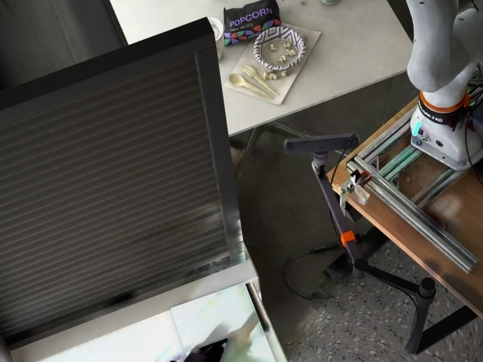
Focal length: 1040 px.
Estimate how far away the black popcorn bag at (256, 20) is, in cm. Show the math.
Actual size ≈ 16.5 cm
Edges: (224, 26), (279, 16)
Size in pixels = √((279 − 224)² + (26 − 16)²) = 56 px
Distance = focal length × actual size ÷ size in pixels = 1040 × 16.5 ÷ 56 = 306.4 cm
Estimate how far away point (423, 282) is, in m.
2.29
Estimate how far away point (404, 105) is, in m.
3.78
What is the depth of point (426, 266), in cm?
269.1
